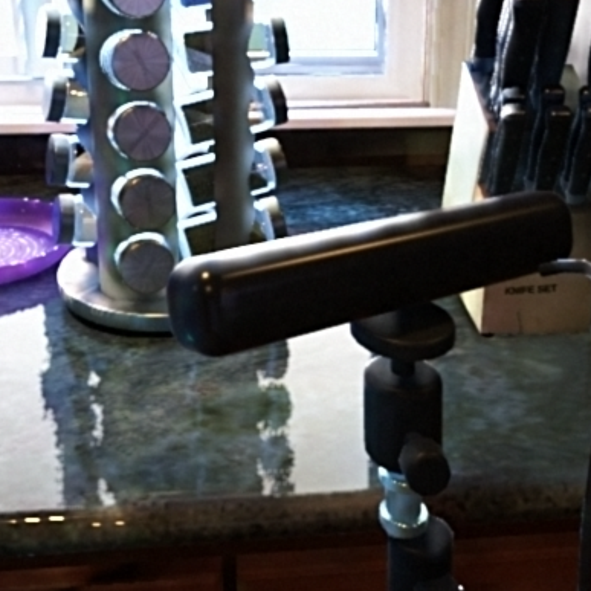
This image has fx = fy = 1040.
### What distance separates the wooden knife block at pixel <501, 147> from point <359, 274> in cm? Spell it out.
Forty-six centimetres

### What's the z-distance of the wooden knife block at pixel <501, 147> from the camera in cm? Spell it out.
Seventy-eight centimetres

### Looking at this photo, what's the depth of point <587, 365> in cm? Spell it out.
Eighty-four centimetres

### Which is closer: point <359, 274>, point <494, 329>?
Point <359, 274>

### I'd like to know the distance between point <494, 329> and point <587, 365>. (in cm) Spell it out.
Eight centimetres

### How far does point <454, 196> lie from the point of view of this shot in cm? Spell it out.
Ninety-three centimetres

